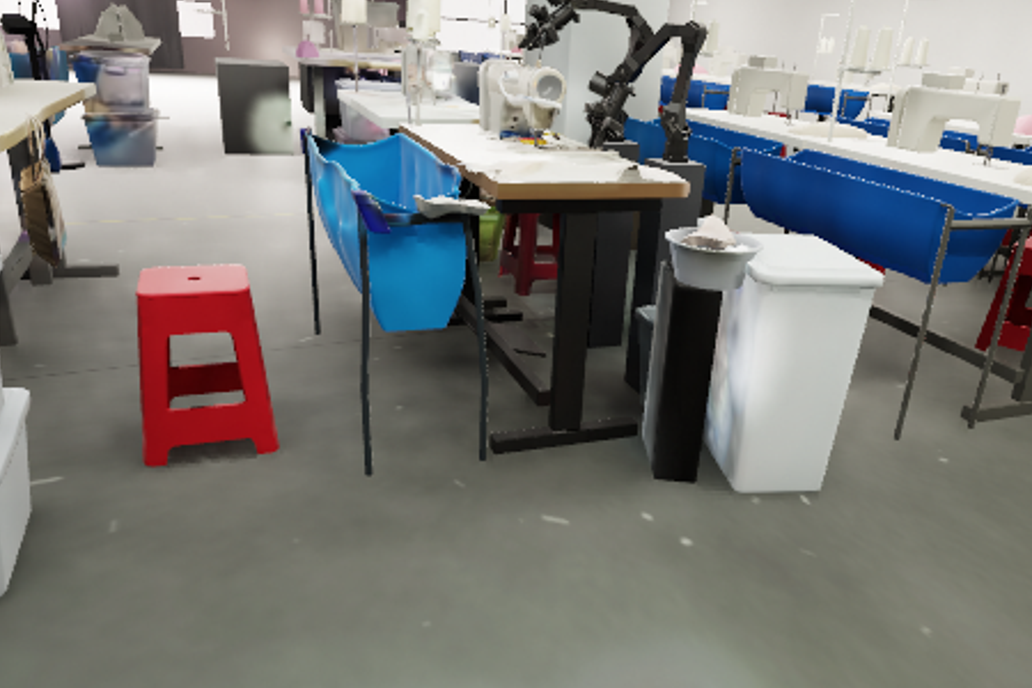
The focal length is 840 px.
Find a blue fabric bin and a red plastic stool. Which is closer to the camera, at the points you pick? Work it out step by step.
Blue fabric bin: at (361, 182), depth ≈ 298.6 cm
Red plastic stool: at (161, 313), depth ≈ 210.8 cm
Compare the depths: 210.8 < 298.6
Closer to the camera: red plastic stool
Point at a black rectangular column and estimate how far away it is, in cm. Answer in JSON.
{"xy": [670, 411], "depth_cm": 225.3}
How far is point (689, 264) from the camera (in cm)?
210.5
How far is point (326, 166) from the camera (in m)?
2.397
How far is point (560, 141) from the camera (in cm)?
290.8
